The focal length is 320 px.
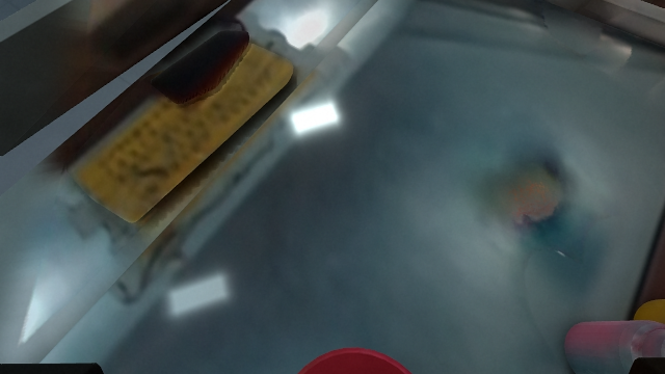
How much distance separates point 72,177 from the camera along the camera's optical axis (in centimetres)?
41.3

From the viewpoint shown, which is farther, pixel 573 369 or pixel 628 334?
pixel 573 369

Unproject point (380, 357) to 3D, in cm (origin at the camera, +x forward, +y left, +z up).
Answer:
(13.1, -2.0, -6.9)

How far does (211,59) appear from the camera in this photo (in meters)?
0.471

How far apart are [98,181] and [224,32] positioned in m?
0.286

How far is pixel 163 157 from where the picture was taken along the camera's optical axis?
0.412 m

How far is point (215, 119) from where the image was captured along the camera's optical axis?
1.422 ft

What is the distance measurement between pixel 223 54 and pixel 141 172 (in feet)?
0.677

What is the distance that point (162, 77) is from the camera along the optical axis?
1.536 feet

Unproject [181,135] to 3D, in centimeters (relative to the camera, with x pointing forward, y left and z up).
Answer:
(42.5, 19.9, 6.8)

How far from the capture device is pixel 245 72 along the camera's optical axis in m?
0.470

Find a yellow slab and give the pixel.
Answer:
(113, 155)

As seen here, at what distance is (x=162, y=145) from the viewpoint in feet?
1.377

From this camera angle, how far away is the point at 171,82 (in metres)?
0.457

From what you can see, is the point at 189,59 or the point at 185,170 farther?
the point at 189,59

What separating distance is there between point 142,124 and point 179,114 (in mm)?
50

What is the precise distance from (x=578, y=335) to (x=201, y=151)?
1.392 ft

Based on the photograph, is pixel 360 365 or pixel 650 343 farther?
pixel 650 343
